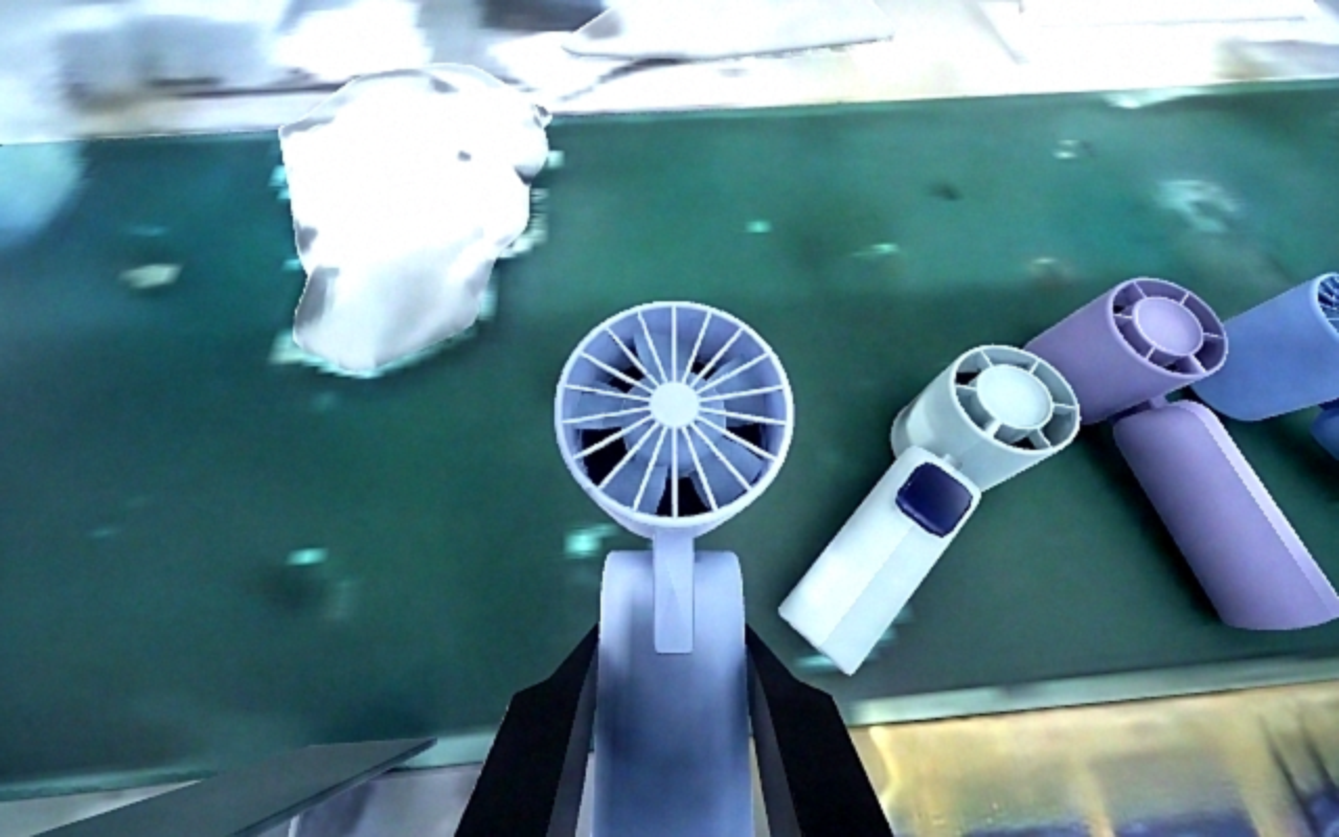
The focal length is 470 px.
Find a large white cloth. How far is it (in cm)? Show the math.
Location: (425, 252)
Edges: (293, 225), (528, 208)
Size in pixels = √((528 - 293)² + (225 - 208)²) = 236 px
Real size ≈ 14.5 cm
Distance = focal length × real size / size in pixels = 470 × 14.5 / 236 = 28.9 cm
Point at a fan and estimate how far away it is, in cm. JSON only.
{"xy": [647, 392], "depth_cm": 10.6}
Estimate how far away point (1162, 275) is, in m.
0.30
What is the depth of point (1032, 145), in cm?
34.9
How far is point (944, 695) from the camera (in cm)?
19.6
